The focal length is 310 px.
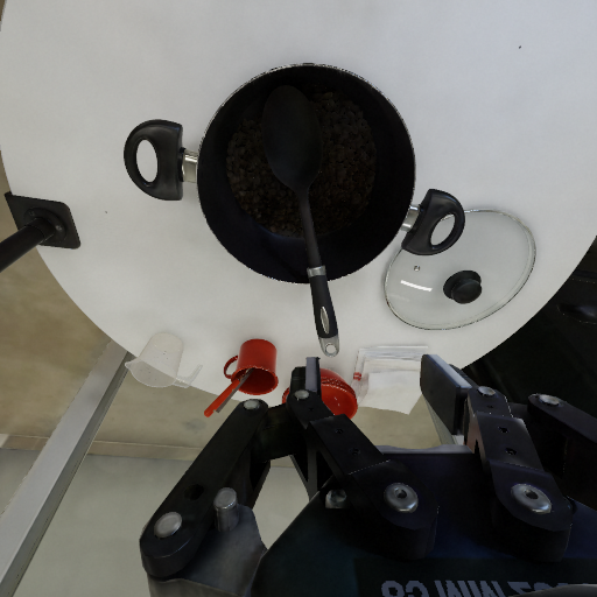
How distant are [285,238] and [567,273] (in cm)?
49.8

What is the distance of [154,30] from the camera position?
344 mm

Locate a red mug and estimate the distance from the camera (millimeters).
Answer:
(267, 377), 652 millimeters

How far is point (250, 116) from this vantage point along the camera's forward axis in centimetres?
39.2

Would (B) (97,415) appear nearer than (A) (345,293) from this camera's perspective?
No

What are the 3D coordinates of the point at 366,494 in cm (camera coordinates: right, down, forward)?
(1.4, 4.1, 6.5)

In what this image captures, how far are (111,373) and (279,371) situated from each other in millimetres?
536

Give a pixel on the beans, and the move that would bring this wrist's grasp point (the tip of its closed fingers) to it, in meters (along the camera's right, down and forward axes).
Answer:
(335, 133), offset (0.010, -0.248, 0.234)

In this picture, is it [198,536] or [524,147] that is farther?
[524,147]

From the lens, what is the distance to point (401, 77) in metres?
0.37

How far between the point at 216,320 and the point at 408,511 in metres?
0.58

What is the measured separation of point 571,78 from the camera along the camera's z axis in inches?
14.70

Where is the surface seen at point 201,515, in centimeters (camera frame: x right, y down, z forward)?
(-2.2, 4.8, 7.0)

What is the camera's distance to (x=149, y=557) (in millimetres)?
61

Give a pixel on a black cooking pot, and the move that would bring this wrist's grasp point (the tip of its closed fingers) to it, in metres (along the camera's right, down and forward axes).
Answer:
(357, 243), offset (0.049, -0.118, 0.289)

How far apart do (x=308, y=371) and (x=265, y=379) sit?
1.746 ft

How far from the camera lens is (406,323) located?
1.984 ft

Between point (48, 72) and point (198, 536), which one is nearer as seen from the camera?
point (198, 536)

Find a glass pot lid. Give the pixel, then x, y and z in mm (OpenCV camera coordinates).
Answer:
[437,279], at (231, -32, 519)

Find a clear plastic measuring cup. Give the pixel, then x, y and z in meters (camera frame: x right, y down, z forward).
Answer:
(147, 367), at (-0.302, 0.139, 0.627)

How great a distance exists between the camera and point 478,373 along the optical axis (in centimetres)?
97.4

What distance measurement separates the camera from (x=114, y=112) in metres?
0.39

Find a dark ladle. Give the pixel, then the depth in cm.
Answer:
(295, 113), 38.5 cm
